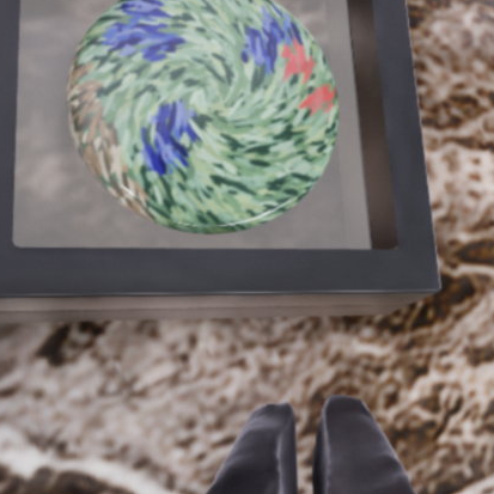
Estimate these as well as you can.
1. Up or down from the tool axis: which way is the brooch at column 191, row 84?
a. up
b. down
a
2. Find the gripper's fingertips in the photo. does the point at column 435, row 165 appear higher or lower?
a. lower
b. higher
b
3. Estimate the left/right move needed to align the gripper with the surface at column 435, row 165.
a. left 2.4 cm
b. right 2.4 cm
b
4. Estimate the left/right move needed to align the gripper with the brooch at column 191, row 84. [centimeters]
left 1.8 cm
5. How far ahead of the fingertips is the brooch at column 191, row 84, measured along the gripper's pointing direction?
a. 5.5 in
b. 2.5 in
b
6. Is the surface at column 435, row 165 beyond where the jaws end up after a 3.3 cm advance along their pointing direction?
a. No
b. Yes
b
